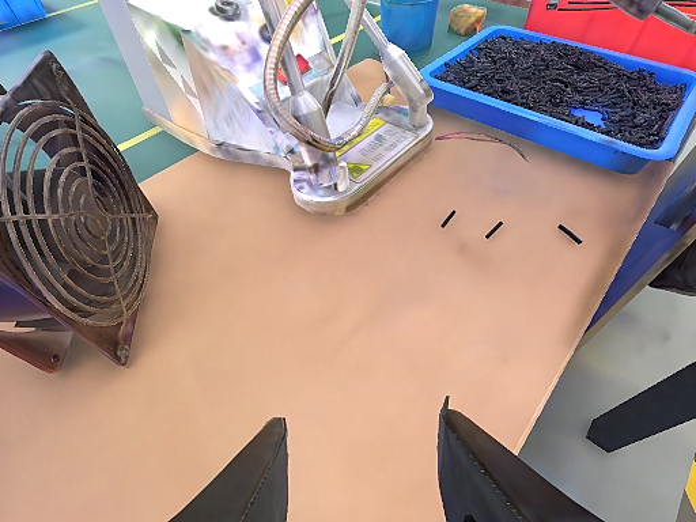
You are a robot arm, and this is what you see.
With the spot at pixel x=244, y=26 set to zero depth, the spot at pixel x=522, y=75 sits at 0.073 m.
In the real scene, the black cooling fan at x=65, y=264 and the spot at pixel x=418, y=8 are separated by 0.408 m, point to point.
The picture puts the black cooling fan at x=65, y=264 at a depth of 0.183 m.
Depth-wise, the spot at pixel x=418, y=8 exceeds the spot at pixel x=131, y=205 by 0.148 m.
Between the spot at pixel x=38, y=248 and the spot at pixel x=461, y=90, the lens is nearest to the spot at pixel x=38, y=248.
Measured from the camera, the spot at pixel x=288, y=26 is 0.188 m away.
